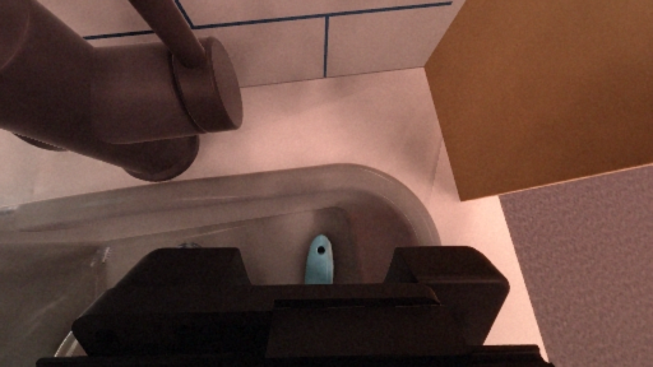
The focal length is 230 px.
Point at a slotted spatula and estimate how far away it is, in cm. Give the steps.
Pixel: (320, 266)
Edges: (307, 259), (332, 259)
Size in the image = 332 - 307 = 25 px
Actual size ≈ 1.7 cm
Distance from the camera = focal length · actual size / size in the image = 230 · 1.7 / 25 = 15.6 cm
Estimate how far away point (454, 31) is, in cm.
9.8
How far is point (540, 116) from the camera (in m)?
0.068
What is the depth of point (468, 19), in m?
0.089
